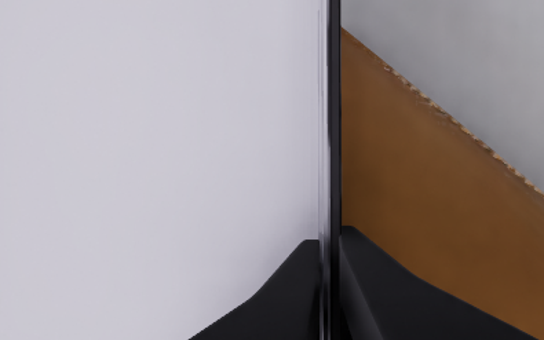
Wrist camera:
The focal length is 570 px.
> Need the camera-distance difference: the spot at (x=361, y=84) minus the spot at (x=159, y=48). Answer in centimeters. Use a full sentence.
Relative to the spot at (x=159, y=48), the spot at (x=361, y=84) is further back by 17.0 cm.
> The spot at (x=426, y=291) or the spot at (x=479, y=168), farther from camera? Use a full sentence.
As for the spot at (x=426, y=291) and the spot at (x=479, y=168), the farther away is the spot at (x=479, y=168).
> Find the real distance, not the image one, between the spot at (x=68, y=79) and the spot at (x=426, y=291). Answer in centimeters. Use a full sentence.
From the spot at (x=68, y=79) to the spot at (x=426, y=291) it is 8.2 cm.
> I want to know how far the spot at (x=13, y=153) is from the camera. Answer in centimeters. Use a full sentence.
The camera's distance to the spot at (x=13, y=153) comes out to 11.3 cm.
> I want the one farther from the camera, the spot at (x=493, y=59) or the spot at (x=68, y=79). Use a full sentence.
Between the spot at (x=493, y=59) and the spot at (x=68, y=79), the more distant from the lens is the spot at (x=493, y=59).
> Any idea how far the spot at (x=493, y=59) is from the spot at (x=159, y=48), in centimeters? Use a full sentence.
The distance from the spot at (x=493, y=59) to the spot at (x=159, y=48) is 28.7 cm.
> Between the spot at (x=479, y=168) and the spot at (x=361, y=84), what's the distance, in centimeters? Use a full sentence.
From the spot at (x=479, y=168) to the spot at (x=361, y=84) it is 7.4 cm.
